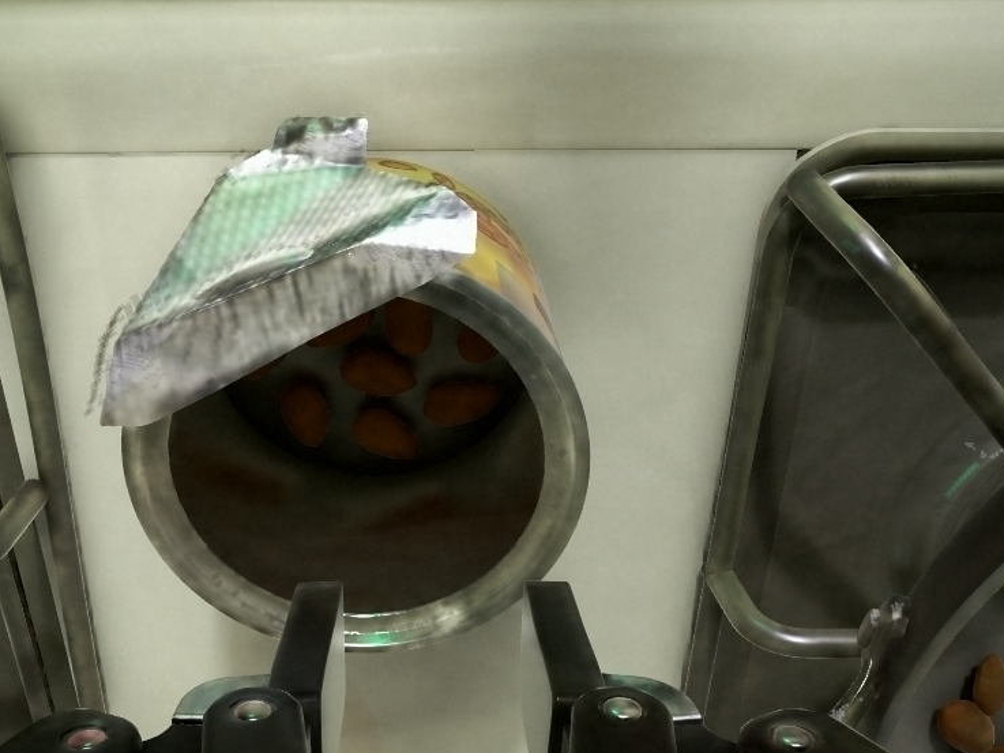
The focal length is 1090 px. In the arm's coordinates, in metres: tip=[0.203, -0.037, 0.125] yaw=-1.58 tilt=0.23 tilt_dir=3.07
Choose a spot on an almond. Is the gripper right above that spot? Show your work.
Almond: pixel (967, 737)
Where the gripper would land: (430, 372)
Error right in the picture ≈ 0.127 m
Error up in the picture ≈ -0.071 m
Picture right, in the arm's axes = (cos(yaw), sin(yaw)) = (cos(-1.58), sin(-1.58)) = (-0.009, -1.000)
Picture up, in the arm's axes = (-sin(yaw), cos(yaw)) = (1.000, -0.009)
Move = error right · picture right + error up · picture up = 0.127 · (-0.009, -1.000) + (-0.071) · (1.000, -0.009) = (-0.072, -0.126) m
Target = tip + move = (0.203, -0.037) + (-0.072, -0.126) = (0.131, -0.163) m
Distance to move = √((-0.072)² + (-0.126)²) = 0.145 m
Lined up (within 0.02 m)? 0.145 ≥ 0.02, so no
